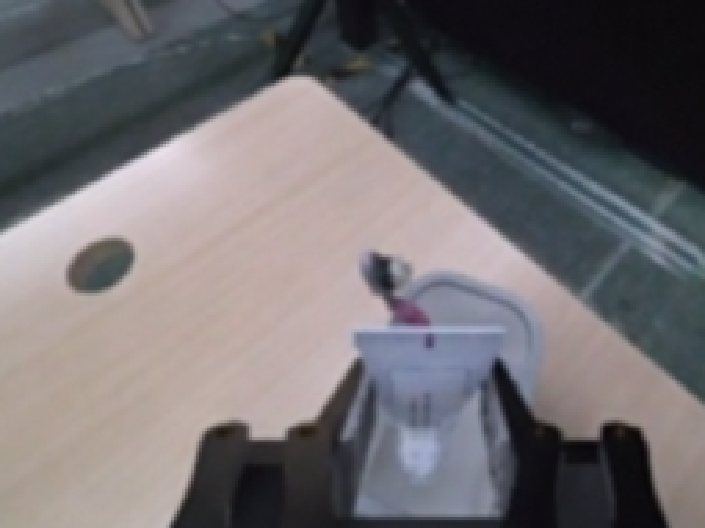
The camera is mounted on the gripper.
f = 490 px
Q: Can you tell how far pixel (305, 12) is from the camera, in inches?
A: roughly 46 inches
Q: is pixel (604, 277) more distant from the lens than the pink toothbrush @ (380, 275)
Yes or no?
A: yes
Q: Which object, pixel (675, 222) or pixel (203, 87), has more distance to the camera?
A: pixel (203, 87)
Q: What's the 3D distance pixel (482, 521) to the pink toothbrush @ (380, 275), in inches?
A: roughly 5 inches
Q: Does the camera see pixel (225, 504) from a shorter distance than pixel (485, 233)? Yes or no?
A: yes
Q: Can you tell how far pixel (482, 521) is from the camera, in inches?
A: roughly 4 inches
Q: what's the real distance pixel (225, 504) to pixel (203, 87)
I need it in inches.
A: roughly 56 inches
